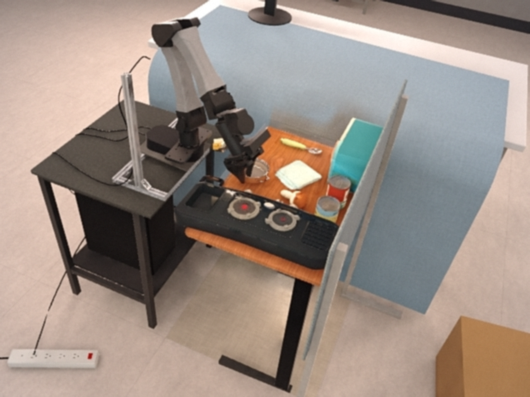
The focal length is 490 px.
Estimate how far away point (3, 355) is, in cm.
174.0
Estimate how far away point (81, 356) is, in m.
1.72
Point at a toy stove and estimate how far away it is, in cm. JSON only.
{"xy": [243, 209], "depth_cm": 134.6}
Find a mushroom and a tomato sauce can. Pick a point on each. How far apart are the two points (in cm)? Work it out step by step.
Mushroom: pixel (296, 199), depth: about 140.5 cm
Tomato sauce can: pixel (334, 191), depth: about 140.1 cm
Offset in the image plane: about 11.2 cm
Depth offset = 140.5 - 140.1 = 0.4 cm
Straight-line distance = sqrt(offset in the image plane^2 + depth offset^2) = sqrt(11.2^2 + 0.4^2) = 11.2 cm
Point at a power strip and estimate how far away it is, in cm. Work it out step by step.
Location: (38, 361)
Edges: (9, 357), (97, 359)
Apparent size = sqrt((97 - 9)^2 + (359 - 357)^2) = 88 px
Real size: about 30.3 cm
Distance from the camera = focal length * real size / apparent size = 490 * 30.3 / 88 = 168.7 cm
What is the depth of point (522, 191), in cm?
268.6
